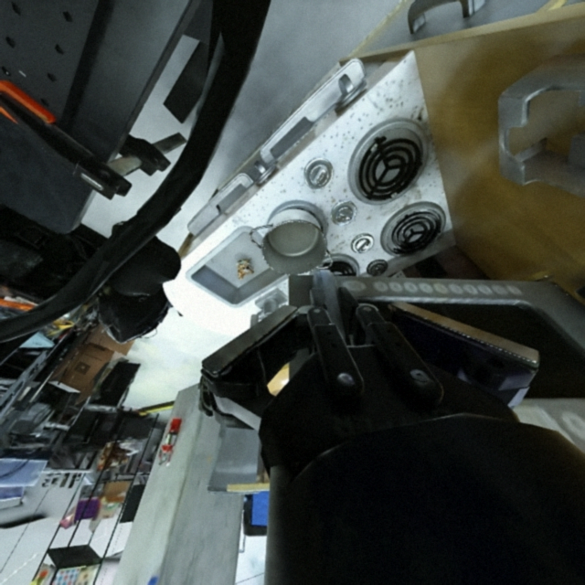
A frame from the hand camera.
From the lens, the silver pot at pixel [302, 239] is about 0.453 m away.
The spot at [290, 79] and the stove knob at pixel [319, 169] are 0.590 m apart.
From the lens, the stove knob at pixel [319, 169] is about 0.361 m away.
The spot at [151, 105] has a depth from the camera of 0.722 m.
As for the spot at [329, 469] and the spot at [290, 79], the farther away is the spot at [290, 79].
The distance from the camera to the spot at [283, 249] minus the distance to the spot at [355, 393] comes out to 0.405 m.
